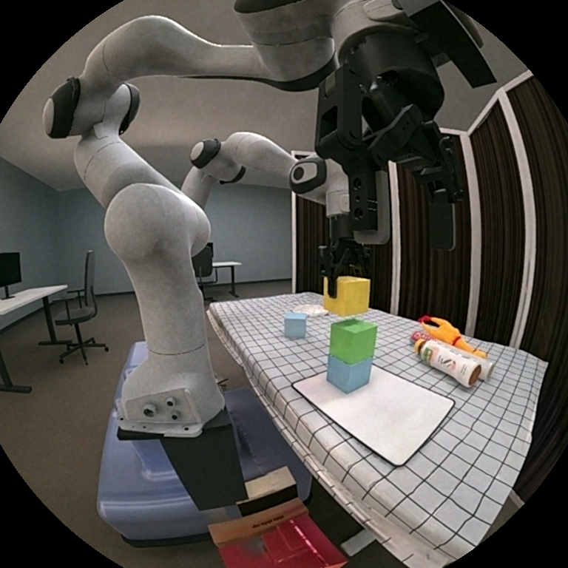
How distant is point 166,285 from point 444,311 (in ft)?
4.160

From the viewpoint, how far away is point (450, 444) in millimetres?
229

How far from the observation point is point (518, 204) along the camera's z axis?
48.5cm

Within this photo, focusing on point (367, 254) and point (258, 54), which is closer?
point (258, 54)

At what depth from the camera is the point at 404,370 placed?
0.487 metres

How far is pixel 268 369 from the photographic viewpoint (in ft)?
1.763

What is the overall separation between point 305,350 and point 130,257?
53.8cm

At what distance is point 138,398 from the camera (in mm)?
281

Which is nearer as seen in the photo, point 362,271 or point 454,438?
point 454,438

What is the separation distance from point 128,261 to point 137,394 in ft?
0.727

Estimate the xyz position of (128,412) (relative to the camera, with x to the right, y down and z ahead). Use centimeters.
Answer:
(-26.9, 22.2, 27.8)

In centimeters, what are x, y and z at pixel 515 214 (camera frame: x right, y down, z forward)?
(92.3, -27.8, 51.8)

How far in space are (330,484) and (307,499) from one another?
54.4 cm

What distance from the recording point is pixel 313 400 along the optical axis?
0.405 metres

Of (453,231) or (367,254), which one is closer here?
(453,231)

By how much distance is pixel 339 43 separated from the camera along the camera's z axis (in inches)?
3.92

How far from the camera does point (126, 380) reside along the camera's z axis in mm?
315

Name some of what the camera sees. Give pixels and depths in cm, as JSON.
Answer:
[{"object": "yellow cube", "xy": [352, 297], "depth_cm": 43.0}, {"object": "green cube", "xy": [345, 344], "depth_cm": 42.1}, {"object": "light blue cube", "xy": [298, 321], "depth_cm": 73.0}, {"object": "white bottle", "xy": [465, 369], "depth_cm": 36.0}, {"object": "white board", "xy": [390, 418], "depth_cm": 32.6}]
